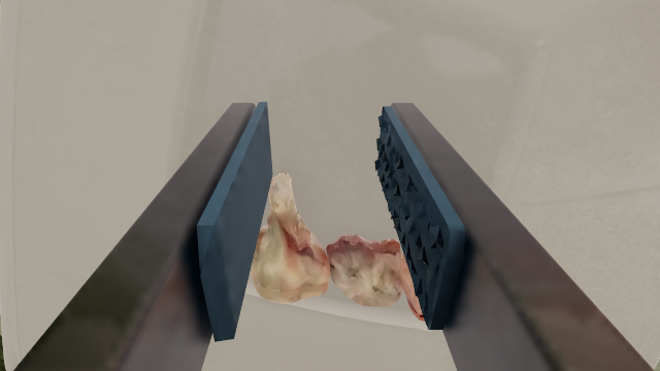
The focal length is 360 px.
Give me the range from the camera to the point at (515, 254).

about 3.9cm

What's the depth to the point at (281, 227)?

about 13.4cm

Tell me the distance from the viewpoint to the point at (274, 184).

about 13.2cm

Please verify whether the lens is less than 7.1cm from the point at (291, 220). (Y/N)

N

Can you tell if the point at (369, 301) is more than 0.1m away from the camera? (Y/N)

Y

